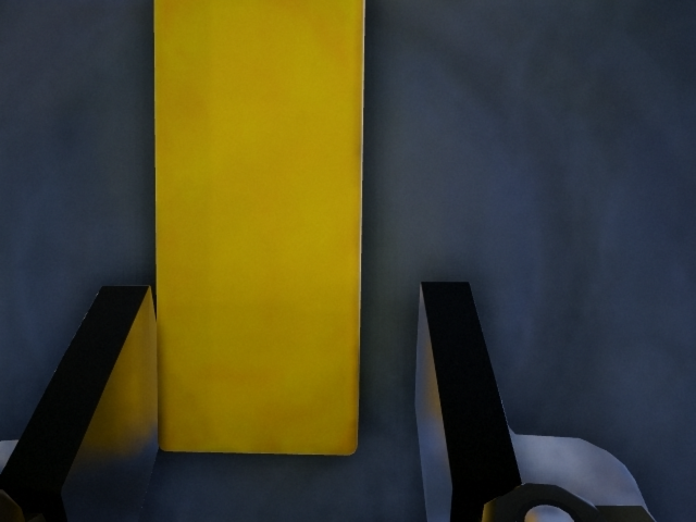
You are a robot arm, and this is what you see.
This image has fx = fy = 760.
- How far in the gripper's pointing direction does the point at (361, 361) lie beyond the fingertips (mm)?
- That'd be 9 mm.
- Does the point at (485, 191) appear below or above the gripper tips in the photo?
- The point at (485, 191) appears above the gripper tips in the photo.
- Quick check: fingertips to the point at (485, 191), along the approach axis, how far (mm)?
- Roughly 22 mm.
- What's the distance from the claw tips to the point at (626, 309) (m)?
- 0.052 m from the fingertips.
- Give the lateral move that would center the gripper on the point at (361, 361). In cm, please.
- Roughly 1.1 cm right.
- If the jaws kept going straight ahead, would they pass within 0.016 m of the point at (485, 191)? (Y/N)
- N.
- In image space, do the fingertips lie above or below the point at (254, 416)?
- The fingertips appear above the point at (254, 416) in the picture.
